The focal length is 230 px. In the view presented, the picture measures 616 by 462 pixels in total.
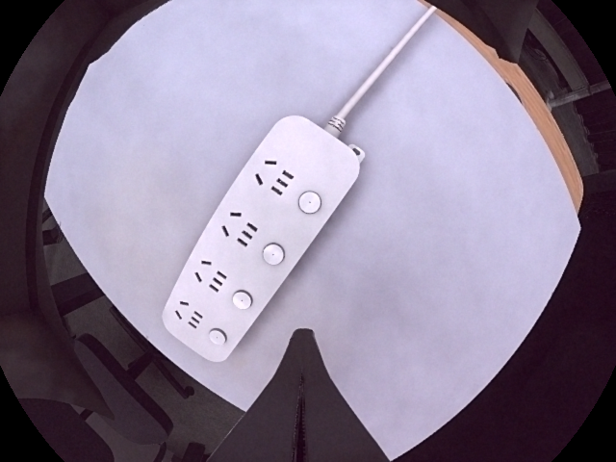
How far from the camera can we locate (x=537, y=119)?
18.6cm

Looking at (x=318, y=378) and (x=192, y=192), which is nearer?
(x=318, y=378)

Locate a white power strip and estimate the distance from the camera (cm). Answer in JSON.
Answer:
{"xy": [234, 251], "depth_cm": 15.3}

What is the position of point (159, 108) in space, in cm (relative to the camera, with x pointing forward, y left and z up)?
(16.9, 14.3, 11.8)

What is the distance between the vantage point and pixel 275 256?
152 millimetres

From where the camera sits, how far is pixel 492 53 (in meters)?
0.176

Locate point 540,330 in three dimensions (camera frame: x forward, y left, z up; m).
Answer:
(0.656, -1.164, -0.499)

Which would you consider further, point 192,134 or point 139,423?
point 139,423

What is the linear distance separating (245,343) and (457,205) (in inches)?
9.24

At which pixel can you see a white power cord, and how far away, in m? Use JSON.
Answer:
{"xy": [383, 65], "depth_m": 0.146}

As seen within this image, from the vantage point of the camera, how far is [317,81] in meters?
0.168

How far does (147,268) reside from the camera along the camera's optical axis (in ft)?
0.612

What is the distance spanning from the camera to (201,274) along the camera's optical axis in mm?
155

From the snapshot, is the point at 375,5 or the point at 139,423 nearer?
the point at 375,5

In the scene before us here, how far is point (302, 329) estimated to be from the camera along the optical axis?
90 mm

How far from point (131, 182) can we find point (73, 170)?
119mm

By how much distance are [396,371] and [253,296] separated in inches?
6.69

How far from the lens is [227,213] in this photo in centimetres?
15.0

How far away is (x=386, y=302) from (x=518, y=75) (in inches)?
14.62
